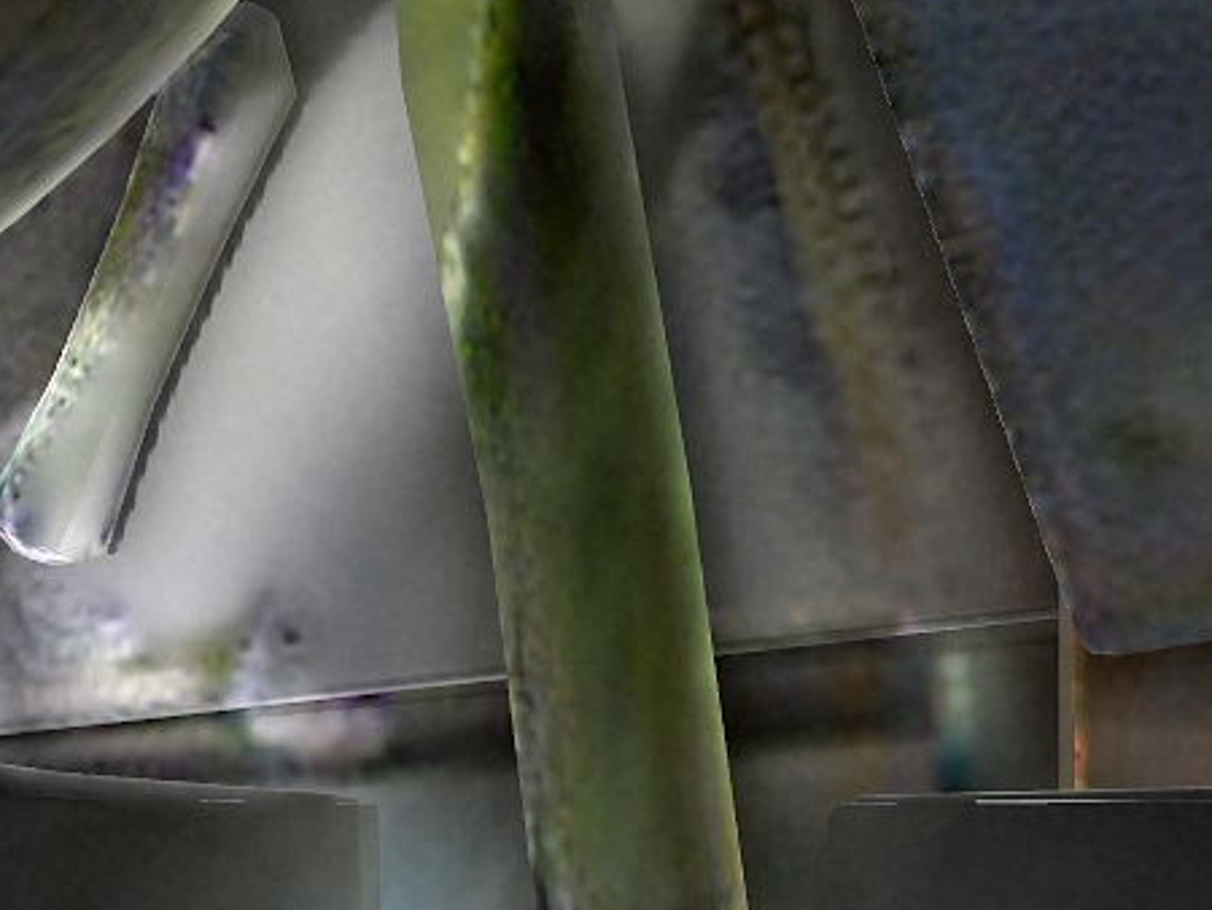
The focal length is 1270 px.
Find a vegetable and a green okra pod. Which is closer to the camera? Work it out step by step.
Vegetable: pixel (141, 332), depth: about 13.4 cm
Green okra pod: pixel (655, 712), depth: about 10.2 cm
Depths: 10.2 < 13.4
Closer to the camera: green okra pod
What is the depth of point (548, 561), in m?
0.105
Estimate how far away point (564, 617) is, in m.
0.104
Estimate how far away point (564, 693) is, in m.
0.103
